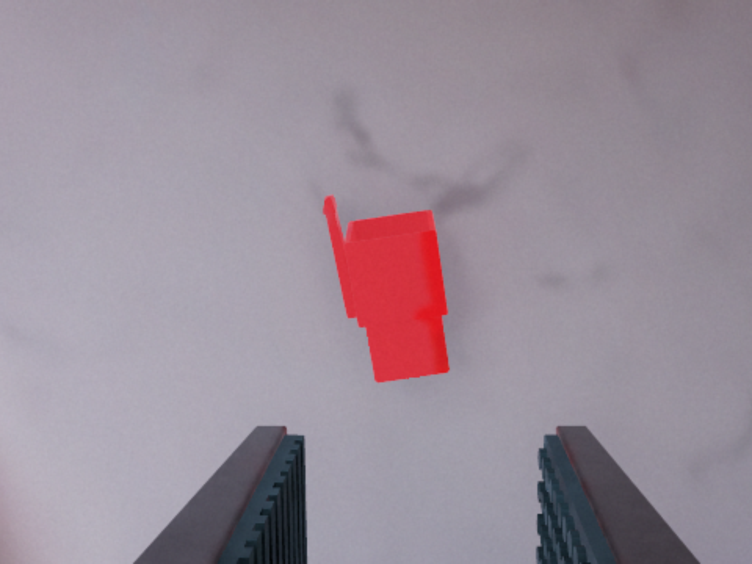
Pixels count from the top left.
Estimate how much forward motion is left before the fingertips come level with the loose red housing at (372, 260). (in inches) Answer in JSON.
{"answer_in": 1.1}

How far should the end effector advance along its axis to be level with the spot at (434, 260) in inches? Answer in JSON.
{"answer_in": 1.2}

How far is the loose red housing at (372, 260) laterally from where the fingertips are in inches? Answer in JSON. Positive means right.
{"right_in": -0.4}

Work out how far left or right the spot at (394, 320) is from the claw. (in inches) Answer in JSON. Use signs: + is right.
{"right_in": -0.2}

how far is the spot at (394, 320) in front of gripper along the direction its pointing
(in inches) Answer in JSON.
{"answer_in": 1.2}

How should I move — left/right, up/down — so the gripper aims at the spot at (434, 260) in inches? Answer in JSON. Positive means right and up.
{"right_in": 0.1, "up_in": 1.3}

